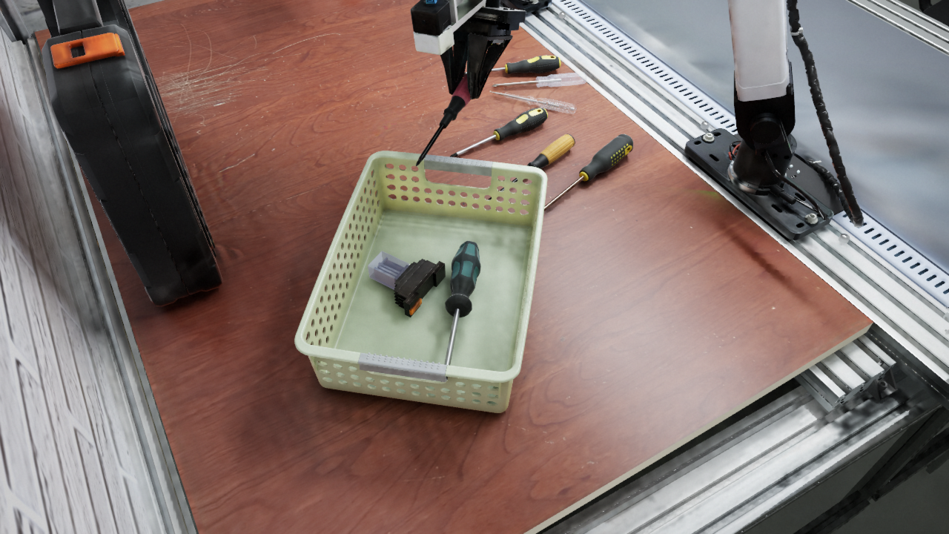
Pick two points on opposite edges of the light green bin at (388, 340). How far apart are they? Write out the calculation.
Real size ≈ 21.4 cm
Opposite edges: (324, 261), (532, 292)
Apparent size = √((532 − 324)² + (292 − 261)²) = 210 px
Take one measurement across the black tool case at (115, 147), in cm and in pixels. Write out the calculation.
Real size ≈ 9.2 cm
Opposite edges: (78, 162), (172, 126)
Apparent size = √((172 − 78)² + (162 − 126)²) = 101 px
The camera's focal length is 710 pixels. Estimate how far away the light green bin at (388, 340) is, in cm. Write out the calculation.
Depth = focal length × real size / apparent size = 710 × 21.4 / 210 = 72.4 cm
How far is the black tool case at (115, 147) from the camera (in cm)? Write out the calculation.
Depth = focal length × real size / apparent size = 710 × 9.2 / 101 = 64.7 cm
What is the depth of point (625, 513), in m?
0.69
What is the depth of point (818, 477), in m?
0.72
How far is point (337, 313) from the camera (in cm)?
75.4
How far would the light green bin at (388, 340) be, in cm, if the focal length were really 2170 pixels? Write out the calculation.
Depth = focal length × real size / apparent size = 2170 × 21.4 / 210 = 221.1 cm
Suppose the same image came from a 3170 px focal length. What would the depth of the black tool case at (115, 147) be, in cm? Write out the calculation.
Depth = focal length × real size / apparent size = 3170 × 9.2 / 101 = 288.8 cm
